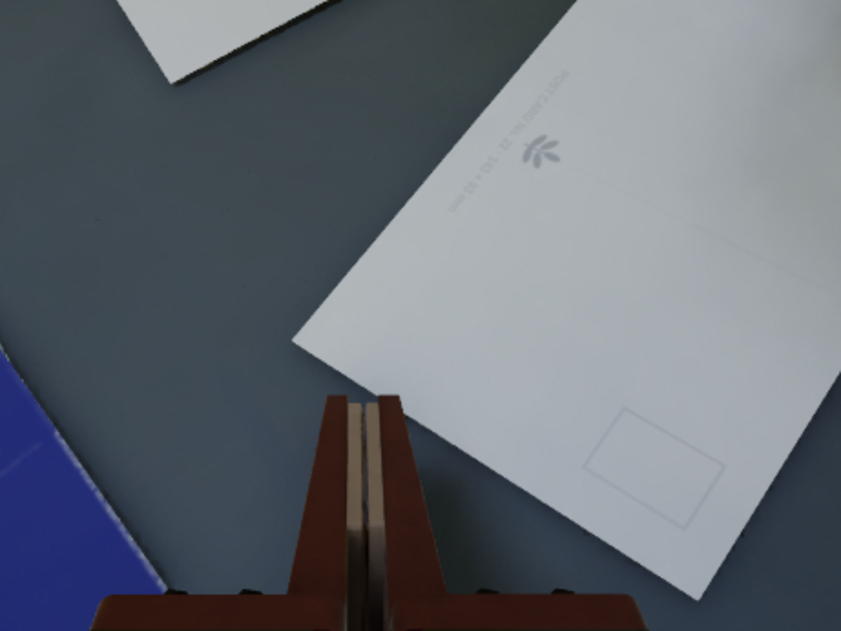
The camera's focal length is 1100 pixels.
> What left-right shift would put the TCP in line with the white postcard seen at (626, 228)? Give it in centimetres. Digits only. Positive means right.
5.5
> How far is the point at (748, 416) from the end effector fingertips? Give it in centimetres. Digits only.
7.4
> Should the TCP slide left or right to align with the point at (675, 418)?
right
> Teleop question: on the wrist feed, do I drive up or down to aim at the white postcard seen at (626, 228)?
up
